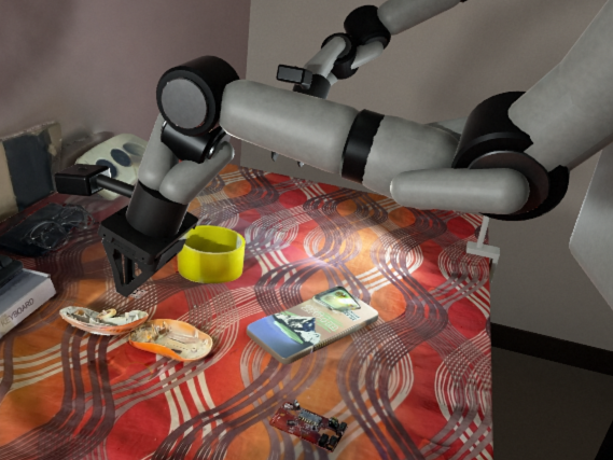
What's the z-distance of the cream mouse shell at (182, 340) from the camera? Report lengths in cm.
68.5 cm
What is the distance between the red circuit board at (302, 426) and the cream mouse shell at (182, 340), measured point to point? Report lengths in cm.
18.9 cm
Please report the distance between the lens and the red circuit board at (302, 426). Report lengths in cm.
58.0 cm
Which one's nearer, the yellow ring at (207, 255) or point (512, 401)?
The yellow ring at (207, 255)
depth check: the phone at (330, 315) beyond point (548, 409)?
No
